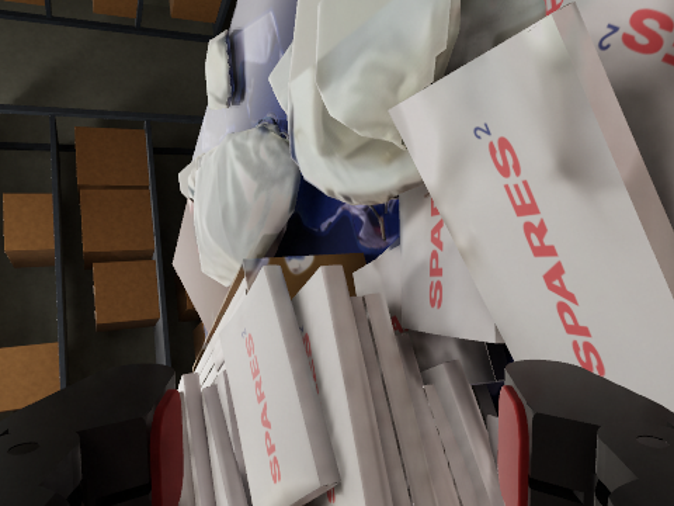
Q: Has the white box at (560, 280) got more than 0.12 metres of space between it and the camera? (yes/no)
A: yes
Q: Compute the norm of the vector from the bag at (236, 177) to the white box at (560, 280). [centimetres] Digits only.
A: 54.7
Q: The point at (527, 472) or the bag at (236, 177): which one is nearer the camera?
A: point at (527, 472)
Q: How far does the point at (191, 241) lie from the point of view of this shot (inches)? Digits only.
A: 55.3
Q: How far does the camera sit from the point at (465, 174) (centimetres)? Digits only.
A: 30.3
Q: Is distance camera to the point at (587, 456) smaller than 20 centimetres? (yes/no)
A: yes
